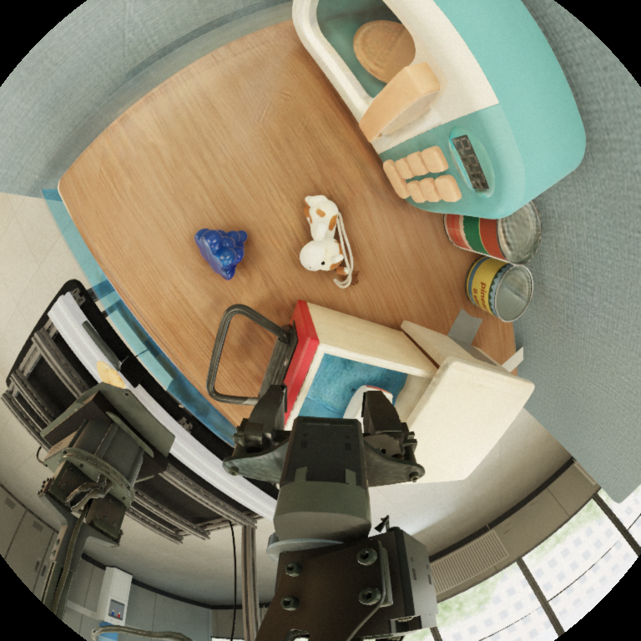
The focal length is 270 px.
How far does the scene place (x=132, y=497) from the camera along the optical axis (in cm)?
21.8

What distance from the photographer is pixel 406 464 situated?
4.40 inches

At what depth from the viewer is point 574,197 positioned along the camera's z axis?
14.1 cm

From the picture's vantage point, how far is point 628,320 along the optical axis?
13.0 cm

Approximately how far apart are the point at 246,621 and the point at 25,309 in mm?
1461

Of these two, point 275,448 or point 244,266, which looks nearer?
point 275,448

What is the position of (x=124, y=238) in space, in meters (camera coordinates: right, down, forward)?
(-0.186, -0.078, 0.206)

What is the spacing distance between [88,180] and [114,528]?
36.2 cm

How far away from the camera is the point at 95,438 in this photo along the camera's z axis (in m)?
0.213

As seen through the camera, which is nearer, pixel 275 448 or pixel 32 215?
pixel 275 448

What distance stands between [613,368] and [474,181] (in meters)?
0.259

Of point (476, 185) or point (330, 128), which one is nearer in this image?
point (476, 185)

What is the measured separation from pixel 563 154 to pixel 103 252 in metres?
0.376

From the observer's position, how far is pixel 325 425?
103 mm

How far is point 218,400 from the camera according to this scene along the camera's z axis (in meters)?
0.237

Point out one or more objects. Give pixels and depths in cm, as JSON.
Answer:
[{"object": "white brown toy", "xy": [323, 221], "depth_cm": 21.2}, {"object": "tin can", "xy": [502, 282], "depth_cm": 22.7}]

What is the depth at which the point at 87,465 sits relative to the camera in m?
0.179

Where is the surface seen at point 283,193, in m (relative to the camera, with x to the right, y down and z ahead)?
(-0.032, -0.111, 0.219)
